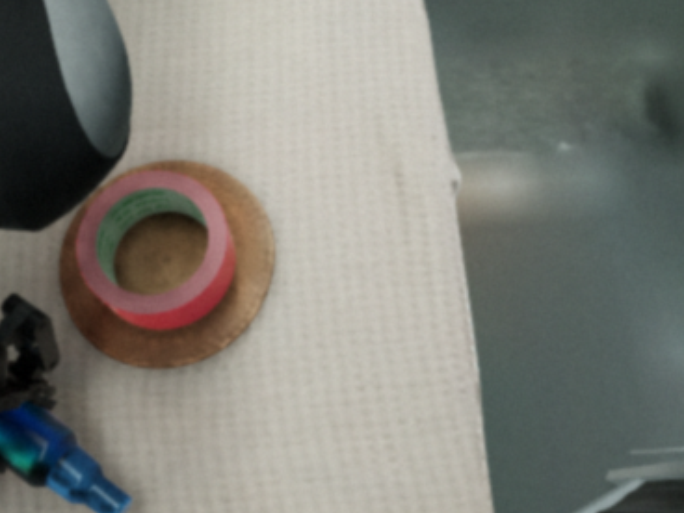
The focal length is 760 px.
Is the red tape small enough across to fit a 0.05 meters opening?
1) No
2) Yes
1)

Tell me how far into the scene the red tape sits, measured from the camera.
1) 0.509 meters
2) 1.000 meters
1)

